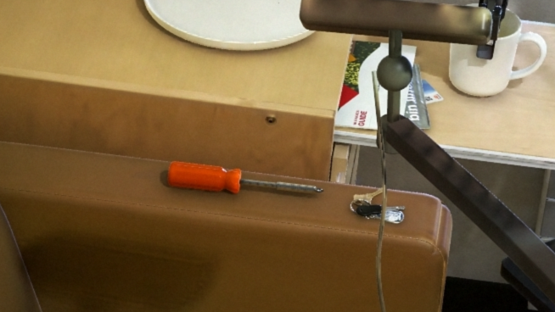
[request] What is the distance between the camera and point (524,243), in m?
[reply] 1.62
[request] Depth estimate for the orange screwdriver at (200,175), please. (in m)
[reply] 2.35
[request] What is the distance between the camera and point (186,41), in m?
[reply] 2.58
